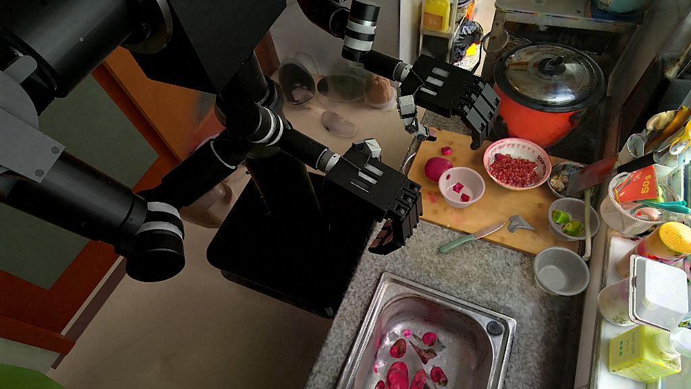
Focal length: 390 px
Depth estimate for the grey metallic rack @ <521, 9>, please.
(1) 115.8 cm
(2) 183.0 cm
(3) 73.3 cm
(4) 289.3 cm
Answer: (1) 115.8 cm
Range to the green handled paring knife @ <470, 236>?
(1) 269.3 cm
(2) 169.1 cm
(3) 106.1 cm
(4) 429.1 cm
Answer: (3) 106.1 cm
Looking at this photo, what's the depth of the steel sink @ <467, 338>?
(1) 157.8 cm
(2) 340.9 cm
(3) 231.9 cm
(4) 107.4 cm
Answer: (4) 107.4 cm
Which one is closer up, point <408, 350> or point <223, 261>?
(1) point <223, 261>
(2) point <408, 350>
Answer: (2) point <408, 350>
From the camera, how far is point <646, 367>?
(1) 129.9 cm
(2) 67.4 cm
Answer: (2) 67.4 cm
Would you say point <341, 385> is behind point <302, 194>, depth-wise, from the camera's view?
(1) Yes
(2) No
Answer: (2) No
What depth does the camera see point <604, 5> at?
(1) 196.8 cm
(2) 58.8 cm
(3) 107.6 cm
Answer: (3) 107.6 cm
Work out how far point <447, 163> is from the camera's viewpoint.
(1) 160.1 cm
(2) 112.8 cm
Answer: (2) 112.8 cm
